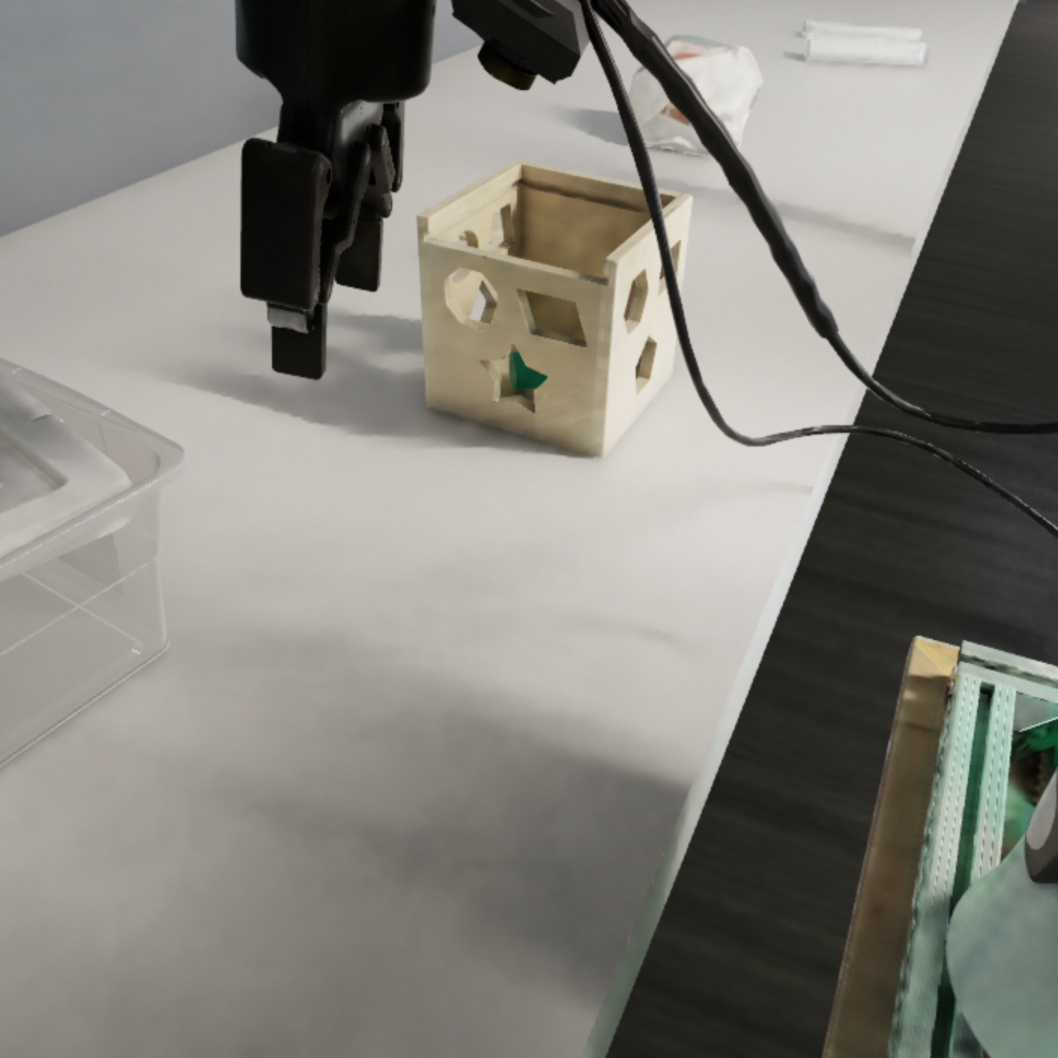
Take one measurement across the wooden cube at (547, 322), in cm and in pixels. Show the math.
Real span ≈ 21.2 cm
Edge pixels: (540, 163), (554, 444)
Apparent span = √((554 - 540)² + (444 - 163)²) = 281 px
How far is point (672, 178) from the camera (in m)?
1.154
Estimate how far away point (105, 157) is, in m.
0.979
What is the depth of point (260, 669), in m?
0.509
